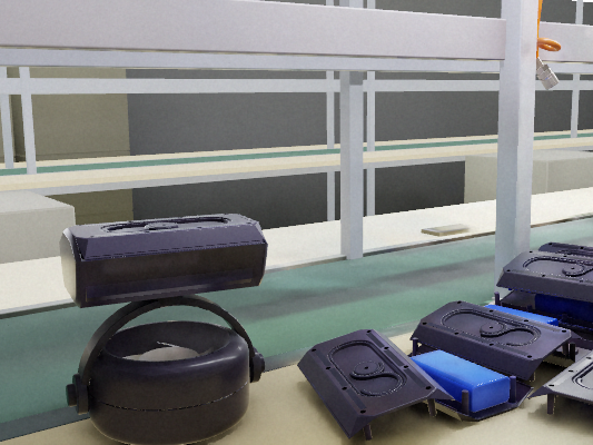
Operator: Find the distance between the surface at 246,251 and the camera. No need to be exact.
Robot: 27 in.
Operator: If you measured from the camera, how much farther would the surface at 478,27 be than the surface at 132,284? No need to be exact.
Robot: 15 in.
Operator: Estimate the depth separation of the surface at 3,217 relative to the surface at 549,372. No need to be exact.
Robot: 48 in.
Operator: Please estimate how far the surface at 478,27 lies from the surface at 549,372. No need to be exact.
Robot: 19 in.
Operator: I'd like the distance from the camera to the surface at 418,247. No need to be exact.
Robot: 61 in.
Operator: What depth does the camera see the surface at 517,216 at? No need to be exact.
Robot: 43 in.
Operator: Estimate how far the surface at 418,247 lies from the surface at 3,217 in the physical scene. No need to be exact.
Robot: 47 in.
